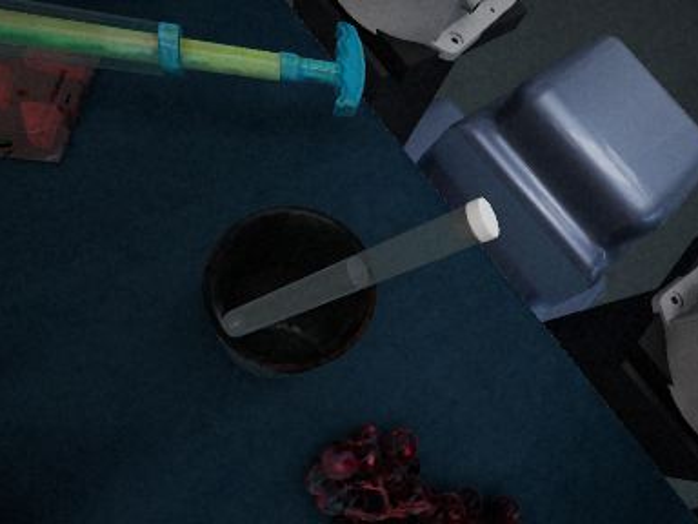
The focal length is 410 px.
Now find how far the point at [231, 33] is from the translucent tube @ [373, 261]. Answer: 28.9 cm
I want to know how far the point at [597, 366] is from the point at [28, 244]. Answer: 48.1 cm
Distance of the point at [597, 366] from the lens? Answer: 38.7 cm
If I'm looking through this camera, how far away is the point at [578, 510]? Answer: 30.3 cm
